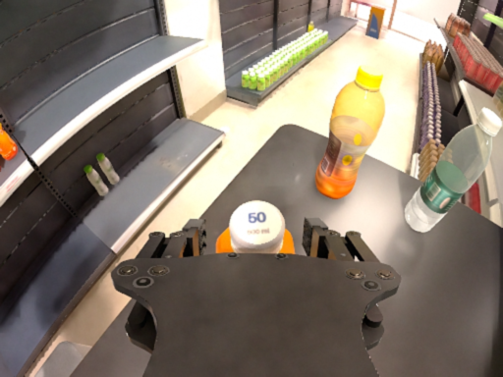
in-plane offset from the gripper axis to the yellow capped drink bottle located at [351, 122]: right: 117 millimetres, up: 74 millimetres
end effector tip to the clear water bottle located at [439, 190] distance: 301 millimetres
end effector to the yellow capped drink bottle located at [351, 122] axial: 157 millimetres
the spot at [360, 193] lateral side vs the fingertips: right
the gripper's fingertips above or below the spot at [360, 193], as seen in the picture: below
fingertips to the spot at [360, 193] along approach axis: 270 millimetres
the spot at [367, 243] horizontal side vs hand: right
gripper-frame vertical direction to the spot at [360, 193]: down
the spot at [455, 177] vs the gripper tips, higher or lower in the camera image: higher
